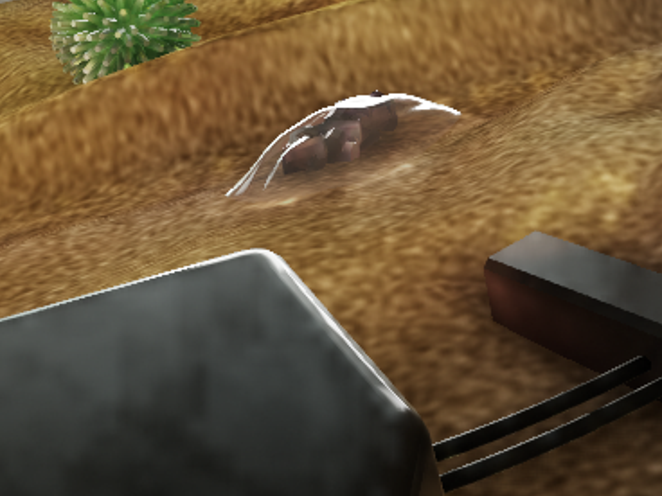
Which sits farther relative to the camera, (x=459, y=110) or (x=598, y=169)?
(x=459, y=110)

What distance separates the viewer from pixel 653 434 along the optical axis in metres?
0.157

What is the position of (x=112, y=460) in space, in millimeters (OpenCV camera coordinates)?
(-23, 22, 135)

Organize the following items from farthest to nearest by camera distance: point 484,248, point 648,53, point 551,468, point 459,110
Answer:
point 459,110 → point 648,53 → point 484,248 → point 551,468

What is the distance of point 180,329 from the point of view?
0.513 feet

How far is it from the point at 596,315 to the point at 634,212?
40 mm

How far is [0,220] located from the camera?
29.0 centimetres

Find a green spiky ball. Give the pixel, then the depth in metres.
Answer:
(135, 9), 0.330 metres

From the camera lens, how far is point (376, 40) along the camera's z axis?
0.985ft

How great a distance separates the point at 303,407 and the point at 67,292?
0.345 ft

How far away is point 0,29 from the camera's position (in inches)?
16.52

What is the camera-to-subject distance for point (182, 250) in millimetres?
232

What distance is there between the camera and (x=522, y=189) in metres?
0.211

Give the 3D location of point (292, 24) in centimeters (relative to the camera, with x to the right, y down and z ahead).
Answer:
(-0.9, -5.3, 30.1)

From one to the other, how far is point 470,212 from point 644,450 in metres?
0.064

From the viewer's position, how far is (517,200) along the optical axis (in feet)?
0.685

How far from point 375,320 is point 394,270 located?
13mm

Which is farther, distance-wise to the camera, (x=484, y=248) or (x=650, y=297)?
(x=484, y=248)
